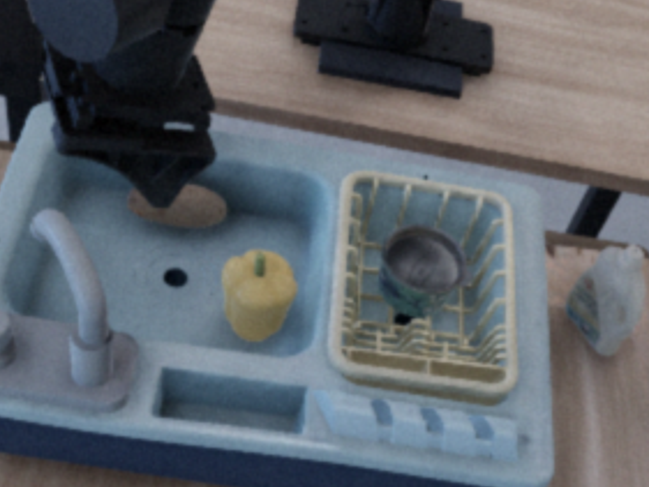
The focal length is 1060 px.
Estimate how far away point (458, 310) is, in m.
0.803
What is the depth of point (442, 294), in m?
0.770
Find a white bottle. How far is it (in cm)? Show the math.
Pixel: (603, 303)
Edges: (584, 270), (639, 318)
Span in pixels = sqrt((639 - 584)^2 + (318 - 270)^2) = 73 px
True span ≈ 5.7 cm
Distance = focal length * true span / span in pixels = 1060 * 5.7 / 73 = 82.8 cm
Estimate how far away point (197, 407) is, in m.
0.702
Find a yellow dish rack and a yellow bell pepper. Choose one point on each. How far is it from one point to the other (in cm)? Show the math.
Yellow dish rack: at (382, 368), depth ≈ 69.3 cm
Yellow bell pepper: at (245, 278), depth ≈ 72.7 cm
Difference across the image ≈ 11.0 cm
Depth difference = 72.7 - 69.3 = 3.4 cm
Distance = sqrt(difference across the image^2 + depth difference^2) = sqrt(11.0^2 + 3.4^2) = 11.5 cm
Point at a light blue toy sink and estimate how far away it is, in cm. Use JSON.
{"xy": [114, 294], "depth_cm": 76.7}
